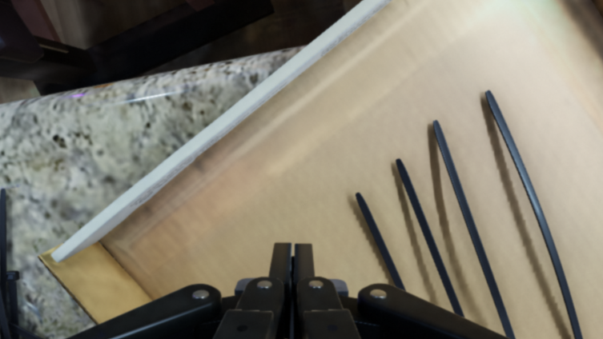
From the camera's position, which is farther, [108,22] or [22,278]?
[108,22]

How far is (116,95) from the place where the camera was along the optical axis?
0.232m

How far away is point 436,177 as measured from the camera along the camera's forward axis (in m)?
0.233

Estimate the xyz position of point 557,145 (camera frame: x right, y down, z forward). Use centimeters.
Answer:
(15.1, -1.4, 22.8)

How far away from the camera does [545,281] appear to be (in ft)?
0.792

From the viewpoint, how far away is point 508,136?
0.222 m

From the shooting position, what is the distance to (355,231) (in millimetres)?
239

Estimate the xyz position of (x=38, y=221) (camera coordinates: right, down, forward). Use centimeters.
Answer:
(-16.6, 3.3, 24.4)

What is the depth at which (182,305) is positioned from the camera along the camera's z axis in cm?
10.8

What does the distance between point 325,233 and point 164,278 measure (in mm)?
107

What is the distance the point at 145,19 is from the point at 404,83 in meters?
1.018

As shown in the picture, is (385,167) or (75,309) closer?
(385,167)

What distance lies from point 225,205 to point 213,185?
0.047 feet

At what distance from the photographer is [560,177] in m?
0.231

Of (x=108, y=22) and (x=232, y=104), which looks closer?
(x=232, y=104)

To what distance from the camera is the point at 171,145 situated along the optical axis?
235 mm

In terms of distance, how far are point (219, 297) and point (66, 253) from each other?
140mm
